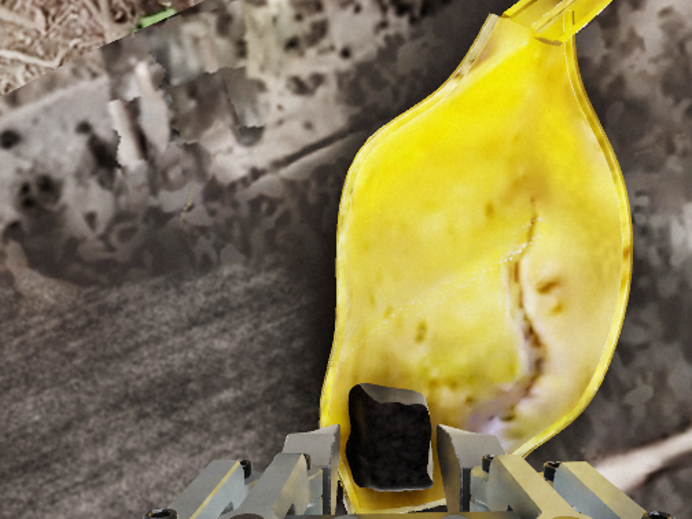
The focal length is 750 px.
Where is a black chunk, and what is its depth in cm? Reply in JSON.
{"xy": [398, 463], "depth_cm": 22.9}
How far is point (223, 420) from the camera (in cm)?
25.0
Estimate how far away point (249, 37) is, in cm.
24.0
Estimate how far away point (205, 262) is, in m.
0.246
